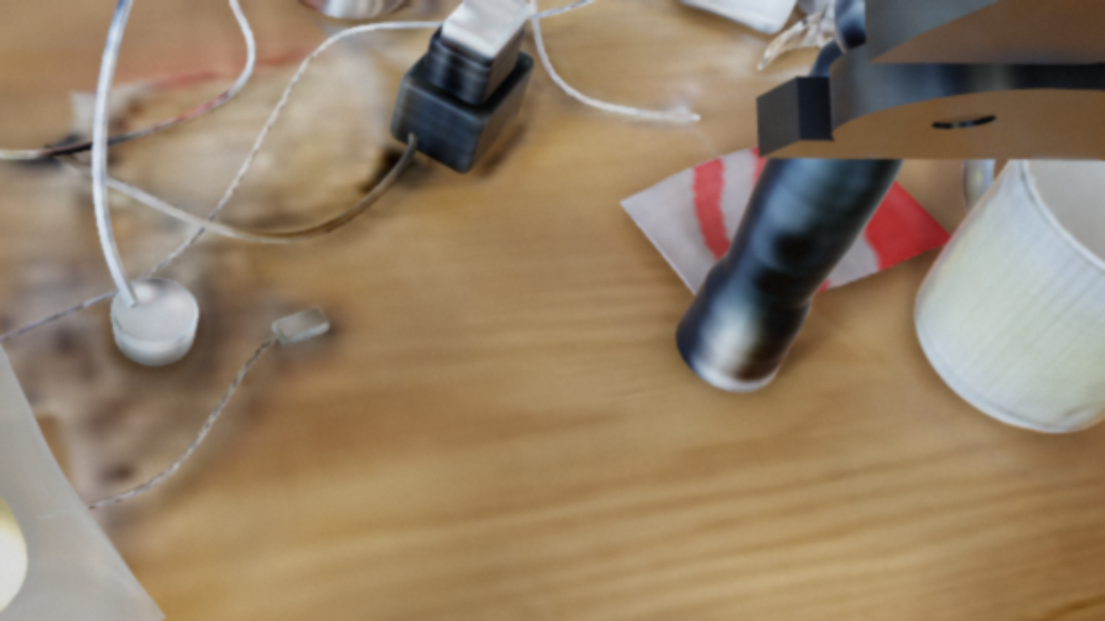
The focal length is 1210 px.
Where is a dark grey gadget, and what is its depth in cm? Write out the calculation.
Pixel: (790, 203)
Edges: (736, 228), (823, 282)
Size in pixels = sqrt((823 - 736)**2 + (282 - 228)**2) = 102 px
Actual size ~ 3.2 cm
Depth = focal length * actual size / size in pixels = 1210 * 3.2 / 102 = 38.0 cm
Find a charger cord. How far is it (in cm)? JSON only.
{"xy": [190, 219], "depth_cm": 41.3}
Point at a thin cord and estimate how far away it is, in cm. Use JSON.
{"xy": [122, 13], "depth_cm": 36.0}
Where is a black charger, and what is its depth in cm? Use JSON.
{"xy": [446, 90], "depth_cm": 43.8}
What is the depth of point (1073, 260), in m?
0.37
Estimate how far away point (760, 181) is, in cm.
37.3
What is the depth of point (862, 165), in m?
0.34
